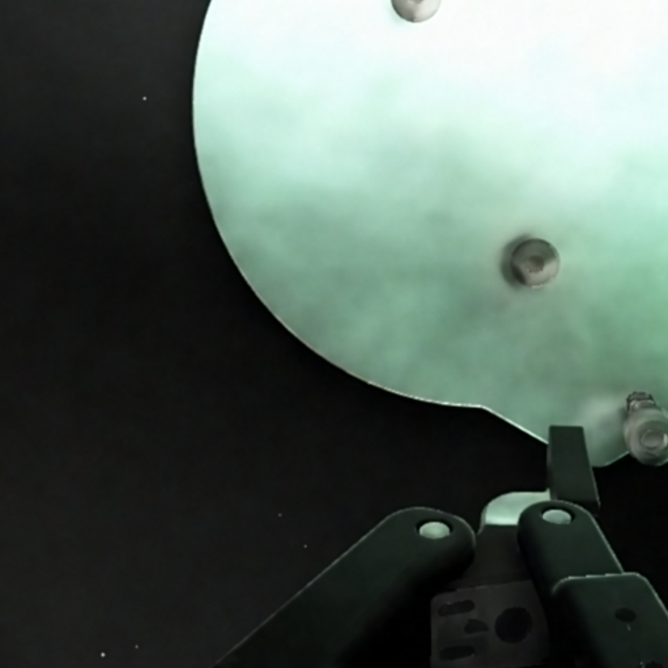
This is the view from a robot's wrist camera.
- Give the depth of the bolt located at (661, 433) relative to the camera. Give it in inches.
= 6.8
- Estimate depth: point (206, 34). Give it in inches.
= 7.7
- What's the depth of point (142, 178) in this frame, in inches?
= 9.1
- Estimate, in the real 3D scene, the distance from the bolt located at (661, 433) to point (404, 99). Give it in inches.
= 4.0
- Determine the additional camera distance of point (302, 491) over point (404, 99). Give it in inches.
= 2.4
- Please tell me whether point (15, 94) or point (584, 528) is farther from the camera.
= point (15, 94)
